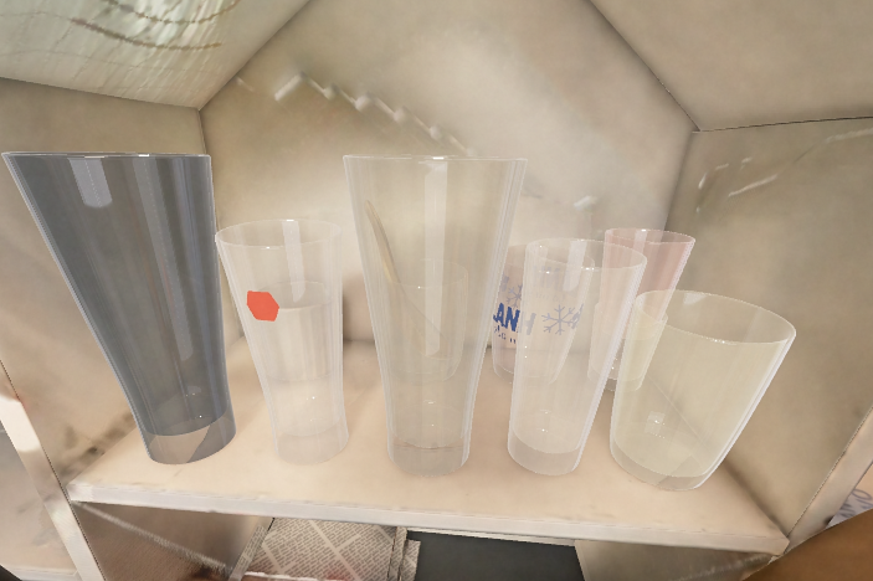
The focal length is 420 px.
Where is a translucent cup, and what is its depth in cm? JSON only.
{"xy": [698, 404], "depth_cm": 20.9}
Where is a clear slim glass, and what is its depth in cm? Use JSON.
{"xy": [303, 371], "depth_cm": 22.5}
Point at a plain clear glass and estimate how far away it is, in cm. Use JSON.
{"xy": [570, 365], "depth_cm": 21.2}
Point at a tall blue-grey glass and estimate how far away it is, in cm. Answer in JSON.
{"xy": [142, 245], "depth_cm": 19.2}
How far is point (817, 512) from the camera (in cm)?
20.8
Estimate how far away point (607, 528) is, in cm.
22.1
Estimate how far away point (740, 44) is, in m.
0.216
